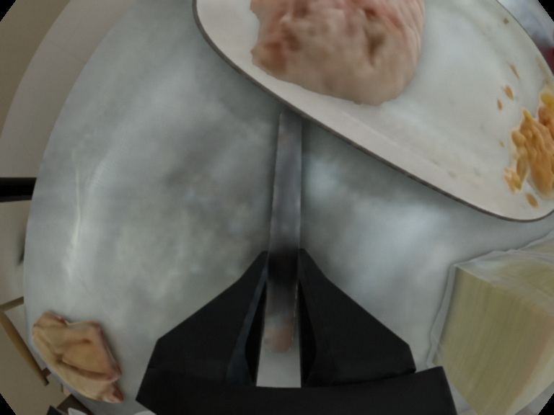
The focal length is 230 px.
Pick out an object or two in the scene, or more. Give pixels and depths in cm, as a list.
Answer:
- silver filling spatula [291,193]: 11.3 cm
- white oval plate [472,47]: 9.6 cm

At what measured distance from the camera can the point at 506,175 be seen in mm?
96

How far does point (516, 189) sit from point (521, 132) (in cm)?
5.4

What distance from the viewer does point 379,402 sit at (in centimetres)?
3.1

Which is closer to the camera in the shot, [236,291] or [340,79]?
[236,291]

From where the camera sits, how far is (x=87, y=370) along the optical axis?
0.13 meters

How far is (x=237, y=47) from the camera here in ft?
0.30

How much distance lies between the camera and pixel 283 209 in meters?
0.11

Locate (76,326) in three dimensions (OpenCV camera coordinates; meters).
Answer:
(-0.186, 0.110, 0.134)

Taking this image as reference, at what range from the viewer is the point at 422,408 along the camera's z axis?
0.089 feet

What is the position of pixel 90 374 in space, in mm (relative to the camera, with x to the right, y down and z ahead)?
(-183, 164, 128)

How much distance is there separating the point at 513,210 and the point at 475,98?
77 millimetres

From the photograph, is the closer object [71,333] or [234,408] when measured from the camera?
[234,408]

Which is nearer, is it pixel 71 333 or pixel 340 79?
pixel 340 79

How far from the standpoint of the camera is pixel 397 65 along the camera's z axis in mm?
91

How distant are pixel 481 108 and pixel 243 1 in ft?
0.54

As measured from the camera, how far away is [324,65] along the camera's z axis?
0.09 meters

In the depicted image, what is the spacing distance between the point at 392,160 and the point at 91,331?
0.25 m
